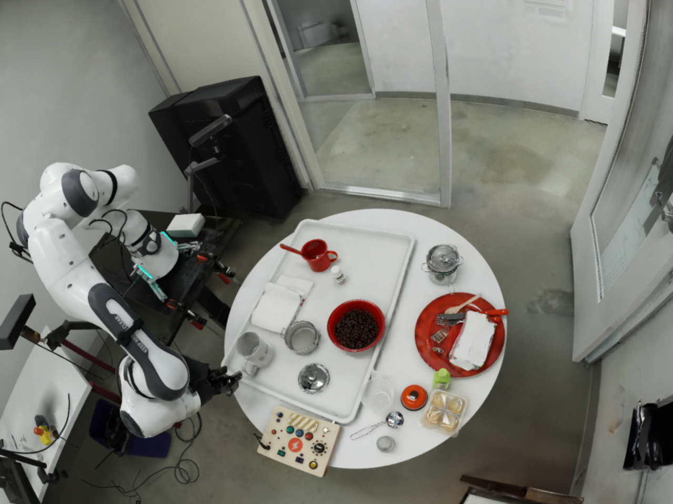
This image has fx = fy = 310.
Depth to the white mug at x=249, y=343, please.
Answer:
approx. 90.8 cm
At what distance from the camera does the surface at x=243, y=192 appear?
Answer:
approx. 233.5 cm
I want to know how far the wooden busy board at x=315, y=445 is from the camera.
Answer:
approx. 68.2 cm
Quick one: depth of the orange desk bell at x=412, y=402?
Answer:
approx. 70.5 cm
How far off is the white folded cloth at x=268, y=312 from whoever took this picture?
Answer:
approx. 98.3 cm
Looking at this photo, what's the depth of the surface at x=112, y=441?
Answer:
approx. 117.3 cm
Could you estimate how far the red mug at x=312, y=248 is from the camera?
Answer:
approx. 108.3 cm
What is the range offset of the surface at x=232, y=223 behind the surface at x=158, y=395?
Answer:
approx. 66.3 cm
